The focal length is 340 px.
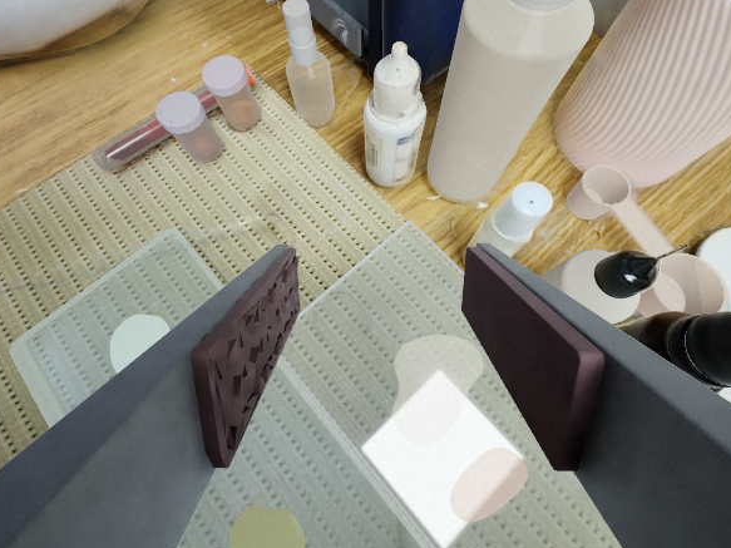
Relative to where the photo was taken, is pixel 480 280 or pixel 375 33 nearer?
pixel 480 280

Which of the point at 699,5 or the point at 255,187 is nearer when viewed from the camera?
the point at 699,5

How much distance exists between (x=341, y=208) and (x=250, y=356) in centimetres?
14.7

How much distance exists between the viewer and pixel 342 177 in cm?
20.3

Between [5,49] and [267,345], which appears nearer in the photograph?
[267,345]

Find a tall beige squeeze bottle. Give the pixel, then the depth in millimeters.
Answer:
(500, 98), 126 millimeters

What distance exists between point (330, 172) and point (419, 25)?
0.279 feet

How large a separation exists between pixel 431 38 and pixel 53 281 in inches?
9.25

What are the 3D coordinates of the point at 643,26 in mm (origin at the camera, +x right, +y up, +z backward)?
(118, 105, -144)

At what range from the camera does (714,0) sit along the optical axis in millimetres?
120

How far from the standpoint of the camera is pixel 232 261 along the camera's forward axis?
187 millimetres

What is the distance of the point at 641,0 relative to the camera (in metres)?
0.14

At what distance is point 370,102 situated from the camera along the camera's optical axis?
158 mm

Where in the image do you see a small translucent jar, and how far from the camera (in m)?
(177,112), 0.178 m

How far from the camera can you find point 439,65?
191 millimetres

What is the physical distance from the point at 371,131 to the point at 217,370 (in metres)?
0.14

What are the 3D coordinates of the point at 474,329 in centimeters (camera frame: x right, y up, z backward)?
(2.7, -1.4, -8.6)

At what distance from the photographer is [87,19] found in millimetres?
218

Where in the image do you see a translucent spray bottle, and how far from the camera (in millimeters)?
[312,78], 183 millimeters

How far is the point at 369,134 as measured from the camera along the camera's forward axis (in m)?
0.17
